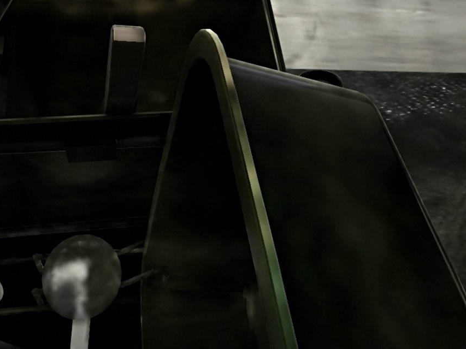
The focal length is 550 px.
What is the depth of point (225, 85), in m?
0.12
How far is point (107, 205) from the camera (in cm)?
26.0
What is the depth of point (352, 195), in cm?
11.6
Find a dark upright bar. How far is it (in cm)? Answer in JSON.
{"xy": [125, 89], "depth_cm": 15.9}
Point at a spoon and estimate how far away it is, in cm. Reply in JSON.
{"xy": [74, 287], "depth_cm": 21.9}
